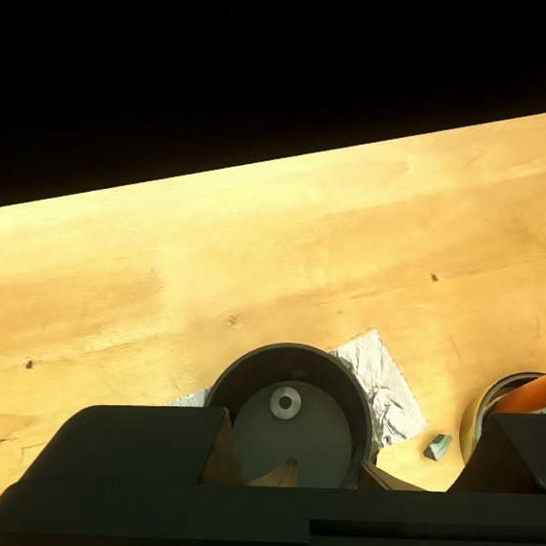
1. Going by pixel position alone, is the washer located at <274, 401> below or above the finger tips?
In the photo, the washer located at <274, 401> is above the finger tips.
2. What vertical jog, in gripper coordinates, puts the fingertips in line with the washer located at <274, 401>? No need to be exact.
In the gripper's own frame, the vertical correction needed to align with the washer located at <274, 401> is 4 cm down.
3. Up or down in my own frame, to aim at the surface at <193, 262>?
Go up to aim at the surface at <193, 262>.
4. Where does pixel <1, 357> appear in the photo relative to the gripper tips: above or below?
In the photo, pixel <1, 357> is above the gripper tips.
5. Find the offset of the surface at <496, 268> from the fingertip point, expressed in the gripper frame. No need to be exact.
It's 13 cm right, 1 cm up and 17 cm forward.
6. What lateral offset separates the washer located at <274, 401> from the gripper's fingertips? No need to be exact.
It comes to 3 cm left.
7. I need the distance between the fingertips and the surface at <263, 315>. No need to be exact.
I'd put it at 14 cm.
